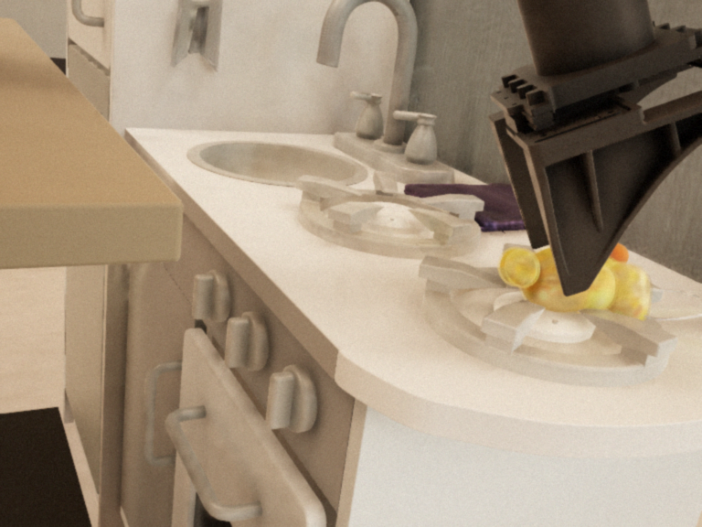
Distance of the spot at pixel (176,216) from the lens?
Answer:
It's about 23.8 cm away.
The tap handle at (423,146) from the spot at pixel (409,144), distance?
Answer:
My estimate is 1.5 cm.
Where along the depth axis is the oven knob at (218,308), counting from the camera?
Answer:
Depth: 53.5 cm.
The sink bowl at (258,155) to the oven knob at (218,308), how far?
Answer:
Estimated: 27.4 cm.
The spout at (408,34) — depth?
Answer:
About 71.7 cm.
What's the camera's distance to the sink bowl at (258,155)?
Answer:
Depth: 77.3 cm.
